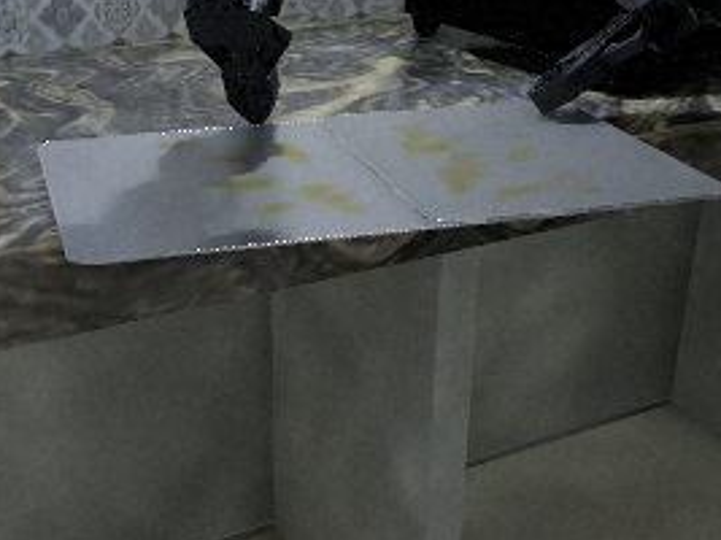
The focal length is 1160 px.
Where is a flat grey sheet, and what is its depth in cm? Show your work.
Pixel: (590, 174)
Opposite edges: (51, 204), (658, 149)
Apparent size = √((658 − 51)² + (204 − 149)²) = 609 px
True size ≈ 56.5 cm
Depth = focal length × true size / apparent size = 1160 × 56.5 / 609 = 107.6 cm
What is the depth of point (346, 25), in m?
1.684
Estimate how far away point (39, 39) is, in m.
1.501
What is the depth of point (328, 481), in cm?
179.7
